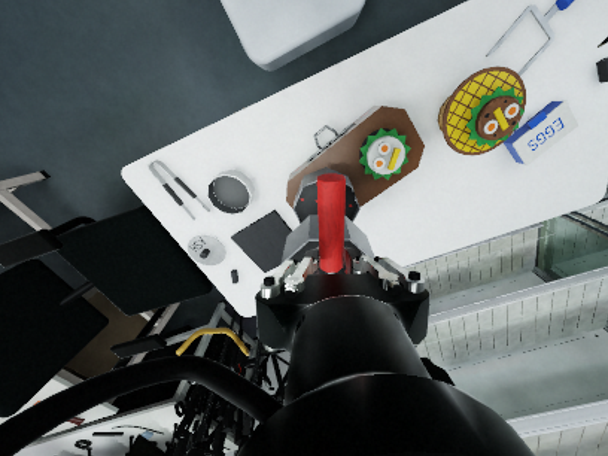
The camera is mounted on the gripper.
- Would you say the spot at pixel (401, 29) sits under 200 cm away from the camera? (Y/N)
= Y
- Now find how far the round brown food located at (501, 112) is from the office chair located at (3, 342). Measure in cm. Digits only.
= 167.4
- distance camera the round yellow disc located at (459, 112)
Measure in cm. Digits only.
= 40.1
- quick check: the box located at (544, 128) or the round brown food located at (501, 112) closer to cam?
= round brown food
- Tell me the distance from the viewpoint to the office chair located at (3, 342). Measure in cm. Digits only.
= 94.3
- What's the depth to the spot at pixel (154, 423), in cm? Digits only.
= 131.1
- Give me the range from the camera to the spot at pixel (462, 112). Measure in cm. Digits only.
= 40.1
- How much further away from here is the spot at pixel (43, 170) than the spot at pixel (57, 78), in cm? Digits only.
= 23.6
